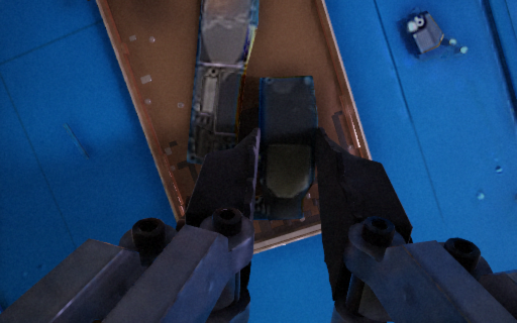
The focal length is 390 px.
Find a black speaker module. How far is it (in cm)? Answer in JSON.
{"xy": [296, 139], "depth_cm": 12.9}
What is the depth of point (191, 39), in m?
0.141
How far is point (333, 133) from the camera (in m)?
0.144
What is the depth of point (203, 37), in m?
0.136
